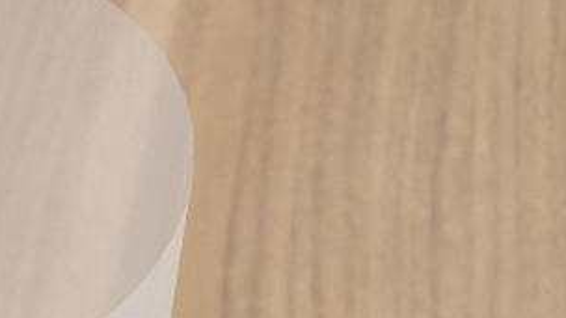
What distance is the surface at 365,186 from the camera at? 0.33 m
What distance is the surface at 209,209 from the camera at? 0.32 m
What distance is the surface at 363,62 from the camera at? 0.35 m
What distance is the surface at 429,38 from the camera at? 0.36 m
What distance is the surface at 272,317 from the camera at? 0.31 m
